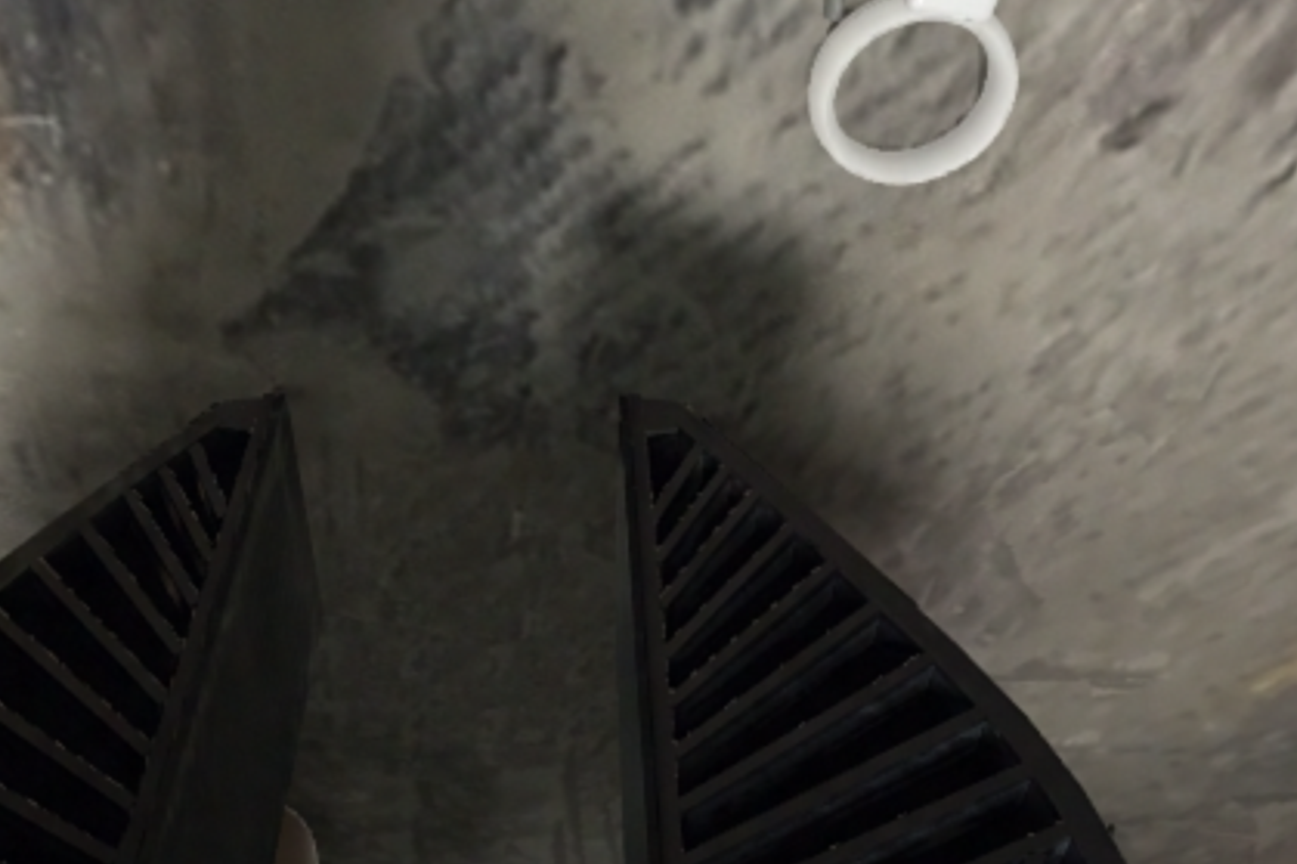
- Set the gripper width for the white ring: how wide is it? Report lengths in cm.
- 2.2cm
